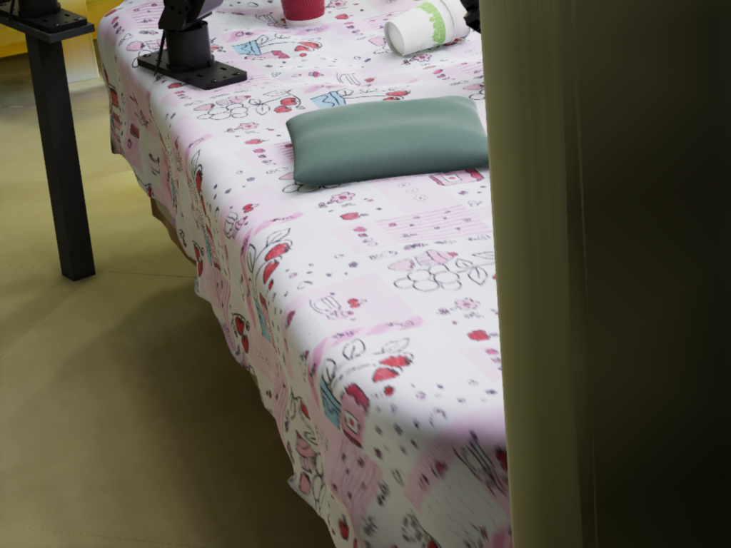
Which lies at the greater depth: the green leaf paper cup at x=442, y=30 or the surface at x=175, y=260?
the surface at x=175, y=260
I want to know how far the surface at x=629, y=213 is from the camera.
155 centimetres
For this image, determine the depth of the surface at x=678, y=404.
163 centimetres
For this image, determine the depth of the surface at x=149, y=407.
289 centimetres
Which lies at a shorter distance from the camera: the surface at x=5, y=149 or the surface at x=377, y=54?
the surface at x=377, y=54
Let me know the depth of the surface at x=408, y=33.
283 centimetres
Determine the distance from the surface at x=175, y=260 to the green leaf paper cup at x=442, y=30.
77 centimetres
